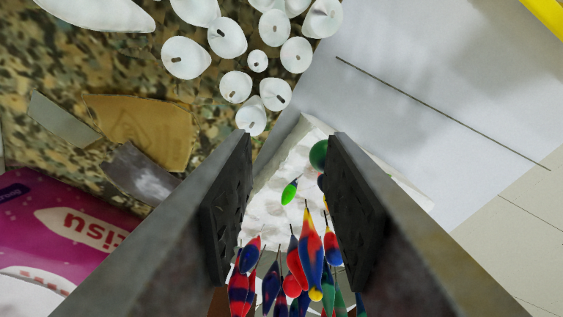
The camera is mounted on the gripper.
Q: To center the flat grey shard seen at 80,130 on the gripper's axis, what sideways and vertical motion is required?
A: left by 18.0 cm, down by 1.7 cm
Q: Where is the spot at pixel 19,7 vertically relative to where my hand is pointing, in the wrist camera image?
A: up by 7.0 cm
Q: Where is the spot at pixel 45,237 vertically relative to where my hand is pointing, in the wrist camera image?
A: down by 9.0 cm
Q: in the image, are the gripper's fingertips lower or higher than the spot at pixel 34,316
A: higher
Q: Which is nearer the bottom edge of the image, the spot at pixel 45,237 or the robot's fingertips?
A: the spot at pixel 45,237
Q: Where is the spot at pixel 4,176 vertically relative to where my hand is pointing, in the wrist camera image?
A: down by 5.3 cm
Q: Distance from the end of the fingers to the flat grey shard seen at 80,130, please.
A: 20.2 cm
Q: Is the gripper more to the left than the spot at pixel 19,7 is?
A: no
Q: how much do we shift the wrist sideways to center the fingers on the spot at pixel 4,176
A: left by 24.7 cm
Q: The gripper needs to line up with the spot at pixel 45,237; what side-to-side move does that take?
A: left by 19.3 cm
